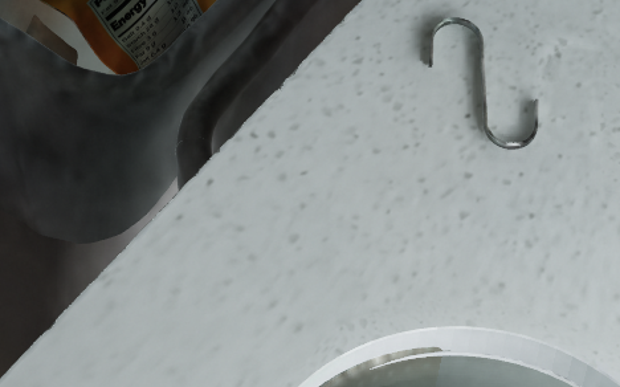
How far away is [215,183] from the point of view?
1968mm

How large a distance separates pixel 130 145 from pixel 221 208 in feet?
1.048

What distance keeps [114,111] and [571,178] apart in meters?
0.338

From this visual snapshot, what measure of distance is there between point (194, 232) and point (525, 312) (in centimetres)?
14.6

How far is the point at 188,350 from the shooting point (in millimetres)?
1922

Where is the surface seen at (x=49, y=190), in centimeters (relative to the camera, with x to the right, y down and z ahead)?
(-13.3, -0.2, 231.3)

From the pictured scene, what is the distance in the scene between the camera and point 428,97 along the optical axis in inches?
78.78

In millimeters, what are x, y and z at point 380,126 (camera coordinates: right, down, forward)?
(31, -29, 1991)

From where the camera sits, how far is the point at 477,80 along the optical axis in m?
2.008

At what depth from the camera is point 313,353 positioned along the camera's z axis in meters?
1.926

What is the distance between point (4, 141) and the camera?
2.302m

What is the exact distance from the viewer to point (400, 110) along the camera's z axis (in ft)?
6.549

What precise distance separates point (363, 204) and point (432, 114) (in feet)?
0.188

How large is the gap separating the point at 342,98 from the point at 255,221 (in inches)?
2.99

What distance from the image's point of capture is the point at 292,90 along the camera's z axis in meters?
1.997

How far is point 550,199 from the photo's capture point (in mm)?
1977

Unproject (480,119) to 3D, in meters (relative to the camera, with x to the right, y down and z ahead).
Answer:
(0.075, -0.032, 1.997)
